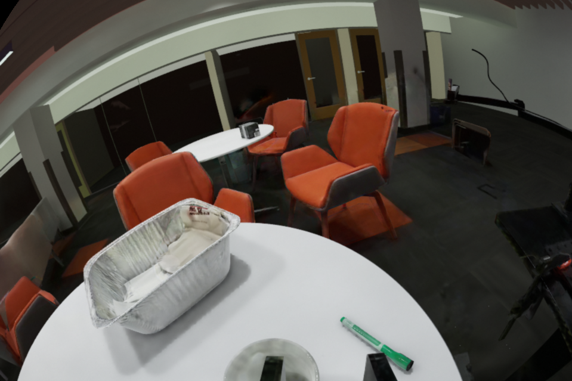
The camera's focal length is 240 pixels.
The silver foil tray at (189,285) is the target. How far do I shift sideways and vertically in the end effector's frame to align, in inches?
Left 7.9 in, down 3.1 in.
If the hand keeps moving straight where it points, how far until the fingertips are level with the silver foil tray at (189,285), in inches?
~10.6 in.
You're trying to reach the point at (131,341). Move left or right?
Left.
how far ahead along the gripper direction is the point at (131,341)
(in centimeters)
~21.6 cm.
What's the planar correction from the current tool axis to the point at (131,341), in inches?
Left 12.8 in, down 7.4 in.
